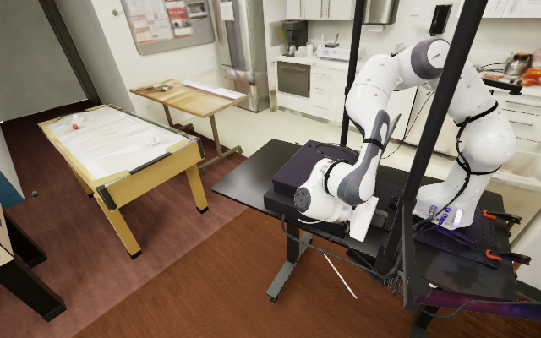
- What depth does the camera see the point at (224, 215) at (m)?
- 2.23 meters
- Is the clamp near (491, 215) nearer than 0.6 meters to the camera or not? Reply YES or NO.
- NO
- Could you check if the point at (148, 311) is closer to the camera than 4 meters? Reply YES or NO.
- YES
- Tell me the distance from the viewpoint to the point at (106, 329). Use m.
- 1.50 meters
- How distant is the clamp near (491, 215) from the point at (224, 215) (m)?
- 1.81 meters
- What's the distance from my viewpoint to the point at (219, 263) (m)?
- 1.83 meters
- How far back from the lens is the point at (507, 199) (m)?
- 1.44 meters
